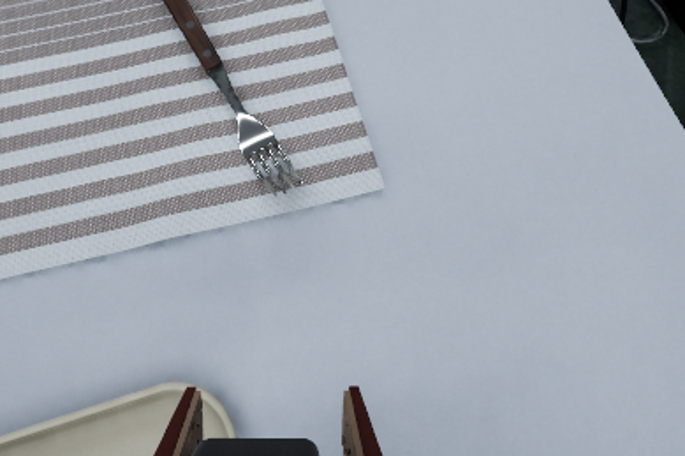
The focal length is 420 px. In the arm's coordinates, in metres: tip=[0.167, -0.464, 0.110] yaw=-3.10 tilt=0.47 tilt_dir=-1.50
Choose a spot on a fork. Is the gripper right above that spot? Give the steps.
Fork: pixel (180, 9)
Spot straight below the gripper: (281, 383)
Error right in the picture ≈ -0.070 m
Error up in the picture ≈ 0.241 m
Picture right, in the arm's axes = (cos(yaw), sin(yaw)) = (cos(-3.10), sin(-3.10)) = (-0.999, -0.042)
Picture up, in the arm's axes = (-sin(yaw), cos(yaw)) = (0.042, -0.999)
Move = error right · picture right + error up · picture up = -0.070 · (-0.999, -0.042) + 0.241 · (0.042, -0.999) = (0.080, -0.238) m
Target = tip + move = (0.167, -0.464) + (0.080, -0.238) = (0.247, -0.702) m
Length of the move = √(0.080² + (-0.238)²) = 0.251 m
Lined up (within 0.02 m)? 0.251 ≥ 0.02, so no
